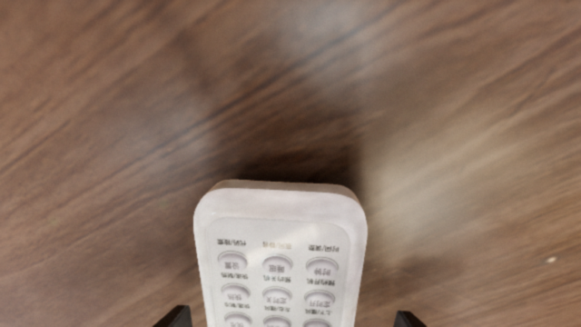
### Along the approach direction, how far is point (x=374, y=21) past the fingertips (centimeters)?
~1.1 centimeters

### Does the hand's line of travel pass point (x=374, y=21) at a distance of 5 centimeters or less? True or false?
false

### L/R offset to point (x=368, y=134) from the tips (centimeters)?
right 2.4 centimeters

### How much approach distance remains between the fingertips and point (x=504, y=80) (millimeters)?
~9 millimeters

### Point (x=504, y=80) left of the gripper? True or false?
false

